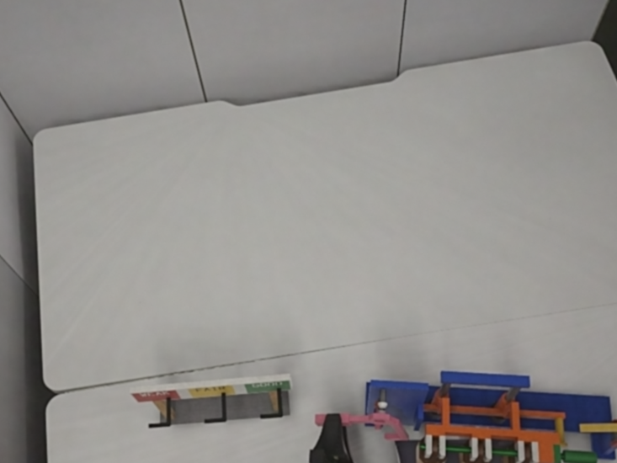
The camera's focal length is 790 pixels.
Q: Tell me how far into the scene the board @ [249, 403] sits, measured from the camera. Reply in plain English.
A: It's about 4.4 ft away.
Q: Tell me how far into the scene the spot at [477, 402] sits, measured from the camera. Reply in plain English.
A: It's about 4.3 ft away.
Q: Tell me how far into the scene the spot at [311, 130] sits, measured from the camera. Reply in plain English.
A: It's about 5.2 ft away.
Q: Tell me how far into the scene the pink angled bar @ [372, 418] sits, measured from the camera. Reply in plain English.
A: It's about 3.8 ft away.
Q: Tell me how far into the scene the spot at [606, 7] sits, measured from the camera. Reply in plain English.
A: It's about 5.4 ft away.
